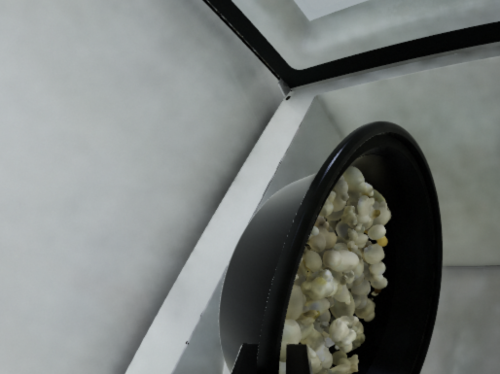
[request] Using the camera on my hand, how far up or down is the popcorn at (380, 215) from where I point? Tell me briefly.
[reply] Target offset 0.045 meters up.
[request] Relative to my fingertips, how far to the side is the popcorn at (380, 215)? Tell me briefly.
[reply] Looks like 0.054 meters right.
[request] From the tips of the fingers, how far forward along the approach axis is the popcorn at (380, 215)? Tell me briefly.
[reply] Something like 0.073 meters.
